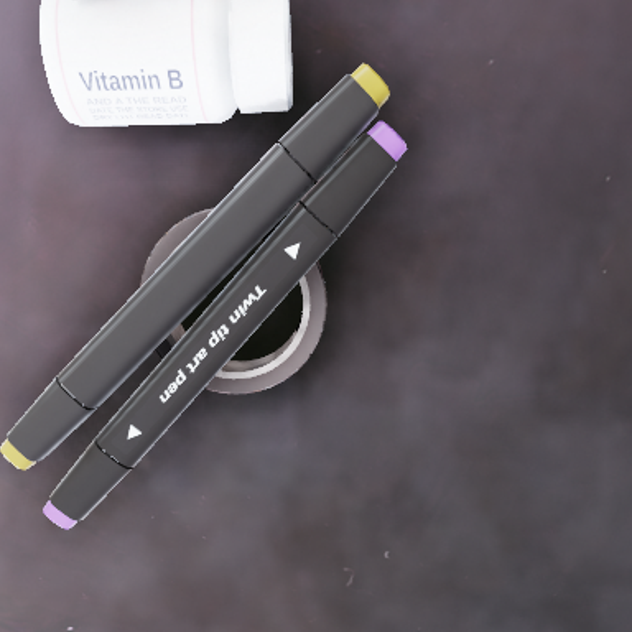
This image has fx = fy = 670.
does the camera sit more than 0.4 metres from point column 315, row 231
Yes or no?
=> No.
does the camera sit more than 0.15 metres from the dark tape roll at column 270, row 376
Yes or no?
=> Yes.
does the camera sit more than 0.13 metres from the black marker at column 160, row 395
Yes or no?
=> Yes.
